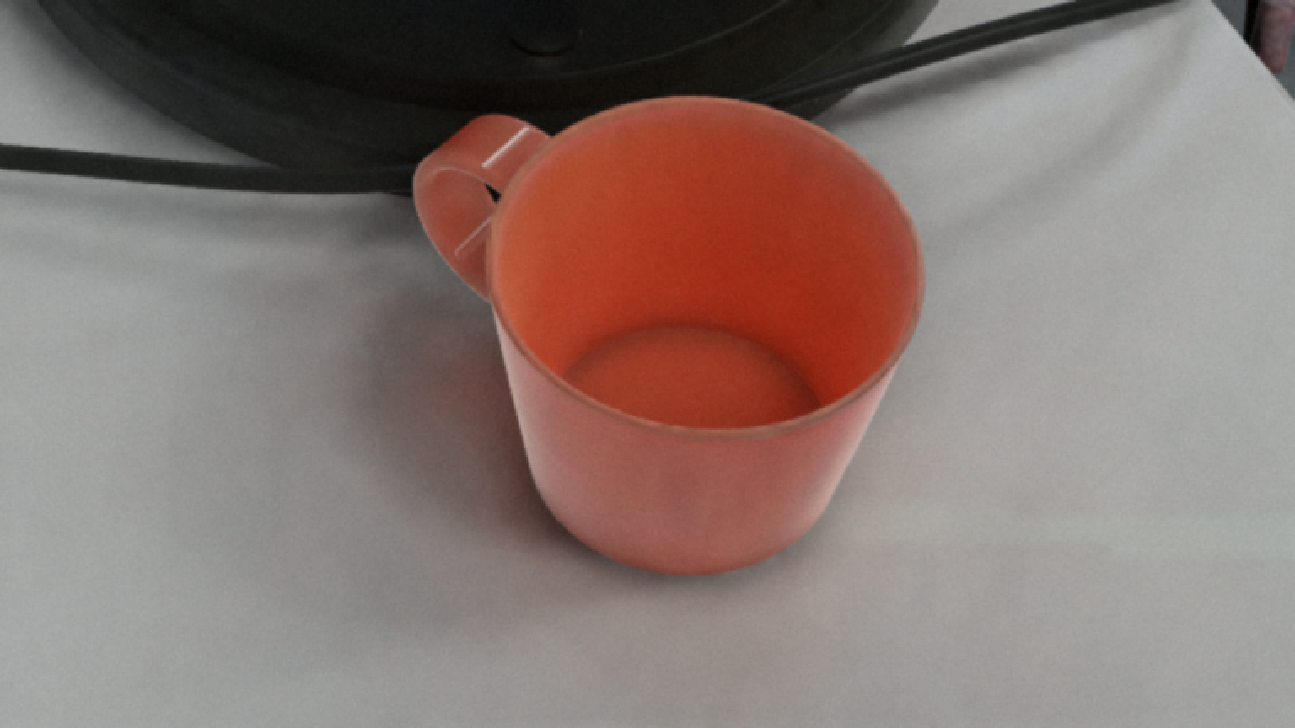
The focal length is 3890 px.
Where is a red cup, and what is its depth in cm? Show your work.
Pixel: (646, 331)
Edge pixels: (617, 106), (802, 534)
Span in pixels = sqrt((802 - 617)^2 + (534 - 106)^2) = 466 px
Actual span: about 6.4 cm
Depth = focal length * actual span / span in pixels = 3890 * 6.4 / 466 = 53.4 cm
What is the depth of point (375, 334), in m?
0.558
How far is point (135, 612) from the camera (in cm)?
52.7
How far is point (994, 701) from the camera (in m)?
0.525
